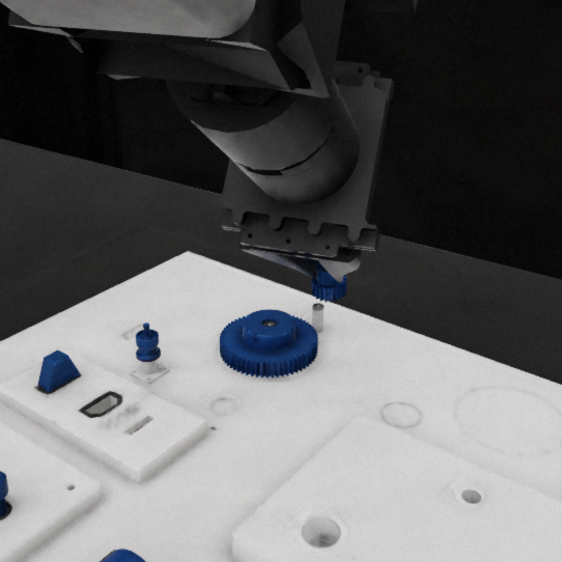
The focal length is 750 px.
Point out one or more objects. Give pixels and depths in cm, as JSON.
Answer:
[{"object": "large blue gear", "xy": [277, 345], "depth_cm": 46.4}]

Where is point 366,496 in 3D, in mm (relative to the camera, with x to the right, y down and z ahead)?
(40, 99, 350)

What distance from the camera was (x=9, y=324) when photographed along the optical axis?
52.4cm

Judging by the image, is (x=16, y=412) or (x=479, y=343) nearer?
(x=16, y=412)

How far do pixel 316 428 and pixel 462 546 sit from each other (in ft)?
0.372

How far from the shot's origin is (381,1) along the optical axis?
0.352 meters

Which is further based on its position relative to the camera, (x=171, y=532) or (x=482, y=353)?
(x=482, y=353)

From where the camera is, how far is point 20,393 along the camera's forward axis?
429 mm

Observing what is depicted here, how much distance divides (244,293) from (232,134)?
0.947 ft

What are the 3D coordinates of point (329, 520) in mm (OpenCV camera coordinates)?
(22, 106, 339)

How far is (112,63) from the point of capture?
9.25 inches

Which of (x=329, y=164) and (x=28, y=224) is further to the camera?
(x=28, y=224)

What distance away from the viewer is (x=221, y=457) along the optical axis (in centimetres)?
39.4

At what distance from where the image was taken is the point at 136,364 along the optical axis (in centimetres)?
47.0

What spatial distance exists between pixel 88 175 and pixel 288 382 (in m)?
0.429

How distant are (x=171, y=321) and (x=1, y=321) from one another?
0.118 meters

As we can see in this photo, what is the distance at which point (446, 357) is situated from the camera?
47.7 cm

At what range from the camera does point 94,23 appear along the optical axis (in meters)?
0.184
